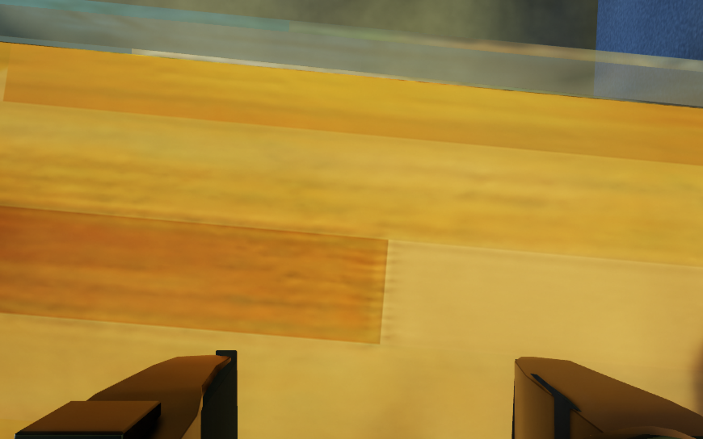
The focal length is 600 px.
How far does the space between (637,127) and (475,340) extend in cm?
8.2

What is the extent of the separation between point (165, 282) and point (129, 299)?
0.01 metres

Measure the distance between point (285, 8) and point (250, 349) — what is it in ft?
2.10

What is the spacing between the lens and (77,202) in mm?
175

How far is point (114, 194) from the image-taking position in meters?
0.17

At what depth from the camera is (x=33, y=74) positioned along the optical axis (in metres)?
0.18

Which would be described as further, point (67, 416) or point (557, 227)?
point (557, 227)

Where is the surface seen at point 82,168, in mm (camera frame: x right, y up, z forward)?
(-79, 15, 176)

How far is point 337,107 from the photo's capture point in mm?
178

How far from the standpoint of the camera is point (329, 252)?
17.5 cm

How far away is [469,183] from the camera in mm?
177

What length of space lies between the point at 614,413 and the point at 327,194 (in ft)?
0.36

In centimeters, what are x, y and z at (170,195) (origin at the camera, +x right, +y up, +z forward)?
(-5.3, 0.7, 17.5)

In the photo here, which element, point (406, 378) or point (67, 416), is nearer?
point (67, 416)

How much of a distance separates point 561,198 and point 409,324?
2.32 inches

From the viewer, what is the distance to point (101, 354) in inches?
6.74

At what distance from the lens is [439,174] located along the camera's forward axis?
6.97 inches

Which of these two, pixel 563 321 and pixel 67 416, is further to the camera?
pixel 563 321

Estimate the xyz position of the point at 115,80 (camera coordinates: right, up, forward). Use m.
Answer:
(-0.070, 0.041, 0.178)

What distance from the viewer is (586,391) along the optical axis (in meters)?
0.09

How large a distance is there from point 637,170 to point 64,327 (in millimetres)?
174
